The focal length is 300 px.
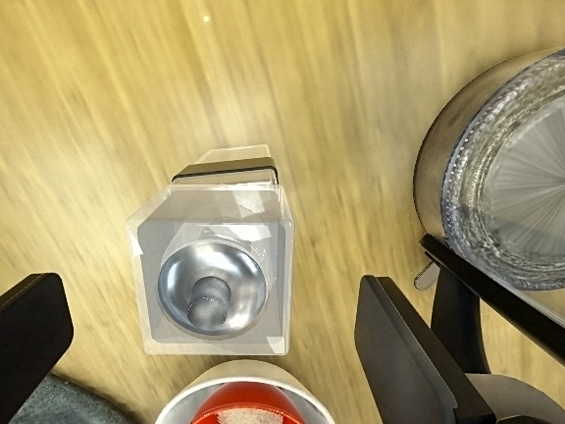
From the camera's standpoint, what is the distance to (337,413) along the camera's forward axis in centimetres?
31.4

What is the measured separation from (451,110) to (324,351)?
0.734 ft

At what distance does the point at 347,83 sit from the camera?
0.695 ft

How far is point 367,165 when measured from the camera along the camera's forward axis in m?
0.23

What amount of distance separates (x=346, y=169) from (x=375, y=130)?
33mm

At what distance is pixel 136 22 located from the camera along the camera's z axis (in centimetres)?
18.8

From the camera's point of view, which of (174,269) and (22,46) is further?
(22,46)

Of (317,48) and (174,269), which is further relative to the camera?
(317,48)

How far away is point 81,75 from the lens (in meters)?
0.20

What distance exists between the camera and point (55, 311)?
0.07 meters

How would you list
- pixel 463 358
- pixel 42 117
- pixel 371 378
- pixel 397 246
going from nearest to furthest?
pixel 371 378
pixel 463 358
pixel 42 117
pixel 397 246

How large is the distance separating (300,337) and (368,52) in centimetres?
23.6

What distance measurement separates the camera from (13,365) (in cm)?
5.7

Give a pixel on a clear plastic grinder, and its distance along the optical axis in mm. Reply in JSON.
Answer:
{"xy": [237, 226], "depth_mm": 77}

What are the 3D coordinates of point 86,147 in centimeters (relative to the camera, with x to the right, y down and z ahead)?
(-14.5, -4.7, 21.1)

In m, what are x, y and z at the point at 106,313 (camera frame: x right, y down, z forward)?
(-0.158, 0.091, 0.258)

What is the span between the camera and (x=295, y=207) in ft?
0.78

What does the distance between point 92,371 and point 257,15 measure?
0.34 metres
